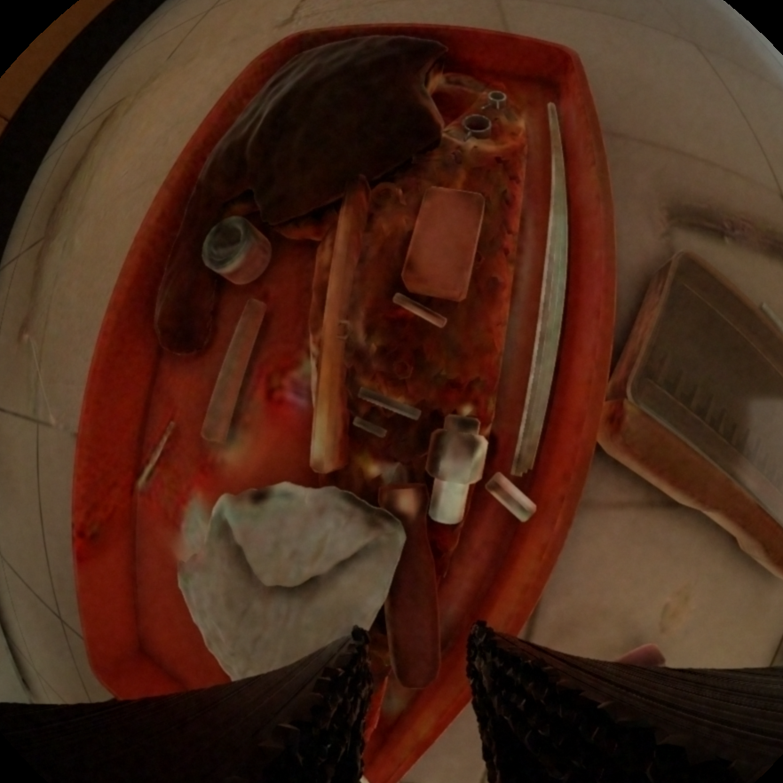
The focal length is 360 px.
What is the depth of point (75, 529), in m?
0.127
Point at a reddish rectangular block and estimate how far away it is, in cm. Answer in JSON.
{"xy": [452, 219], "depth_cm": 11.0}
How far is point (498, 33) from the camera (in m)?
0.120
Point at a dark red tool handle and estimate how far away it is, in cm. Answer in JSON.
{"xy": [415, 629], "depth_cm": 10.8}
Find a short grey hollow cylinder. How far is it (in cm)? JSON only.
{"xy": [234, 257], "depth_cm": 13.9}
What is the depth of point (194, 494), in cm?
16.1
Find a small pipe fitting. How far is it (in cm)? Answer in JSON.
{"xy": [457, 451], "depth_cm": 10.8}
